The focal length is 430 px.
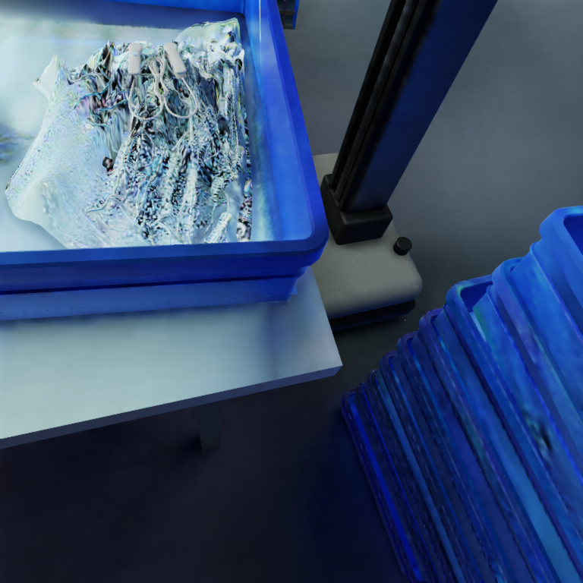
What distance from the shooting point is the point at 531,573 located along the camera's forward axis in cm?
51.6

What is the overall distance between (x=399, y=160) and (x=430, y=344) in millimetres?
430

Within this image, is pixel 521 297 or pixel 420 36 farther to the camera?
pixel 420 36

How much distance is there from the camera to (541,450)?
17.80 inches

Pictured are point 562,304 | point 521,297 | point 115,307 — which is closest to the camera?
point 115,307

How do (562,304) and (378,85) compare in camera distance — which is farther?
(378,85)

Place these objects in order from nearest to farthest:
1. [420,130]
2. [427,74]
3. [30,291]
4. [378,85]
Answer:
[30,291] < [427,74] < [378,85] < [420,130]

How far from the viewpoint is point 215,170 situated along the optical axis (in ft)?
1.28

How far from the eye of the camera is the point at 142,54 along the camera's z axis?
0.38m

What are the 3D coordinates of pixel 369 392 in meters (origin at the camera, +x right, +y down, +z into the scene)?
(0.159, 0.207, 0.880)

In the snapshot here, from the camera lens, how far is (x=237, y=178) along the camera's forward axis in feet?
1.29

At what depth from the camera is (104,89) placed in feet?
1.19

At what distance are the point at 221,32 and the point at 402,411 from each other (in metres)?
0.61

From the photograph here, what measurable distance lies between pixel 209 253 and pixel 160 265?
3.0 centimetres

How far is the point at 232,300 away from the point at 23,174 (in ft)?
0.66

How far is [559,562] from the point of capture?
18.62 inches

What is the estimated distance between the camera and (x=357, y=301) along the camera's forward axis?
39.40 inches

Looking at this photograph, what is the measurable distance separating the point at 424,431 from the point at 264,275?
1.660 feet

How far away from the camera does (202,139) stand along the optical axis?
1.265 feet

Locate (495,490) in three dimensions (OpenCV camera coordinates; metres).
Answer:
(0.251, 0.245, 0.532)

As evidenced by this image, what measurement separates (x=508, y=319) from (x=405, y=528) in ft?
1.97

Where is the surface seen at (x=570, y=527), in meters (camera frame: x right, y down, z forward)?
(0.278, 0.236, 0.430)

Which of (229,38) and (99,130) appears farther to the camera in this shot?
(229,38)
